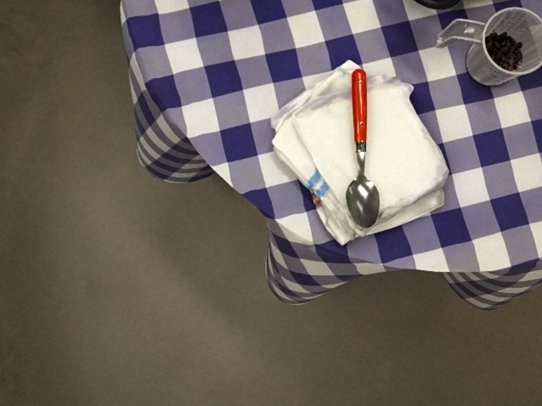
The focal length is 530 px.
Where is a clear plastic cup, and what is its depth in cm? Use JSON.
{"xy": [520, 28], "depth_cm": 68.2}
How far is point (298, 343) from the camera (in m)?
1.39
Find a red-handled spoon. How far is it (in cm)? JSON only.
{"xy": [358, 205], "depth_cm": 64.1}
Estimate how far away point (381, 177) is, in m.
0.66
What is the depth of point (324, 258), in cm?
71.0
